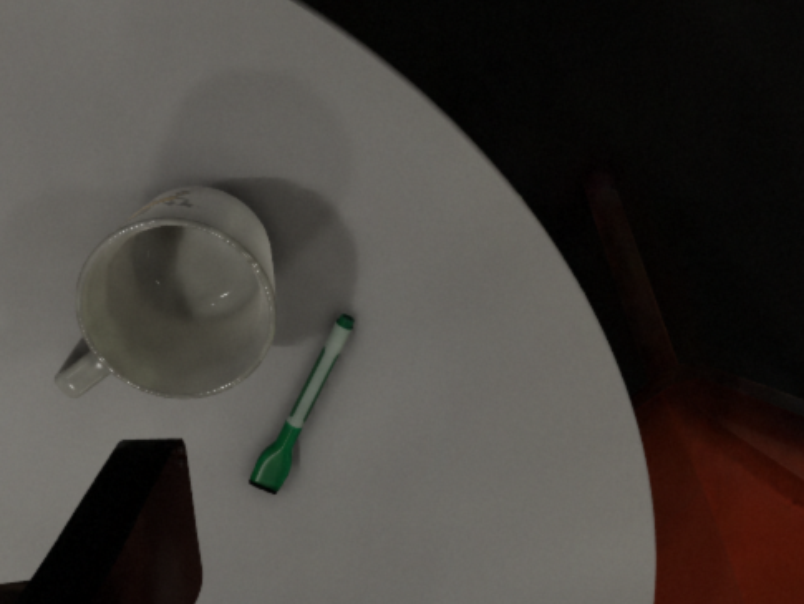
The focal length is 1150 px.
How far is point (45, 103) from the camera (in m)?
0.588
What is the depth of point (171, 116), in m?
0.598
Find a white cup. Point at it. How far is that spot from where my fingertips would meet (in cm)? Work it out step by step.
Where the fingertips would meet: pixel (537, 453), depth ≈ 15.3 cm
White cup: pixel (178, 274), depth ≈ 62.5 cm
Forward = object depth − fingertip depth = 62.5 − 15.3 = 47.2 cm
Right of the fingertips ≈ -18.6 cm
Down from the fingertips ≈ -6.7 cm
Straight-line distance = √(forward² + right² + down²) = √(47.2² + (-18.6)² + (-6.7)²) = 51.2 cm
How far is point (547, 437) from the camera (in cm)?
70.5
